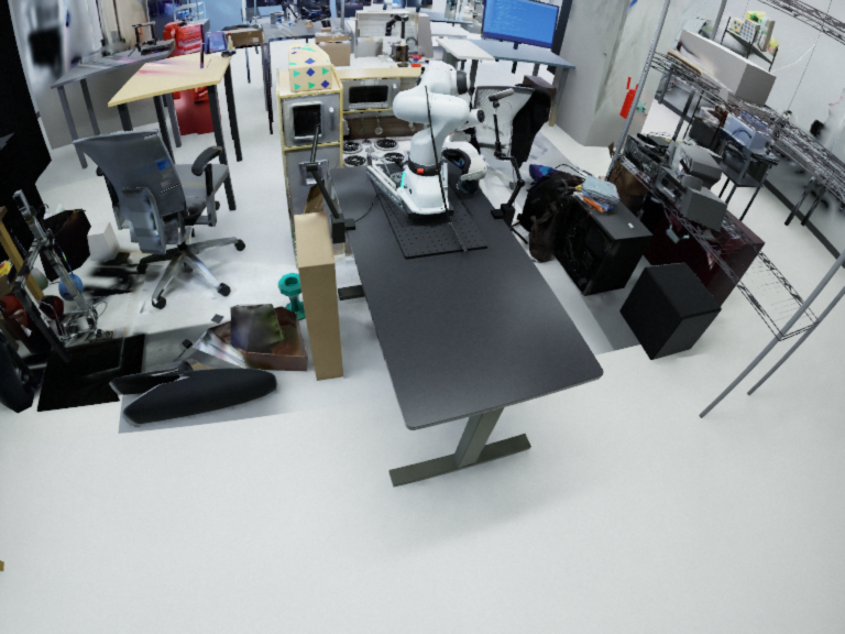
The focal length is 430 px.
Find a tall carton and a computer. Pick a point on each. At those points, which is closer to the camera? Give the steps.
Tall carton: at (315, 221), depth ~ 153.7 cm
Computer: at (594, 259), depth ~ 234.5 cm
Compare the depths: 153.7 < 234.5
Closer: tall carton
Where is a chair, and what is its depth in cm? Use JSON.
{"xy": [151, 205], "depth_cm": 164.2}
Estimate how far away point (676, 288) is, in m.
2.008
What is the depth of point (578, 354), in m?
1.218
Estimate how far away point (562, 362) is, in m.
1.194
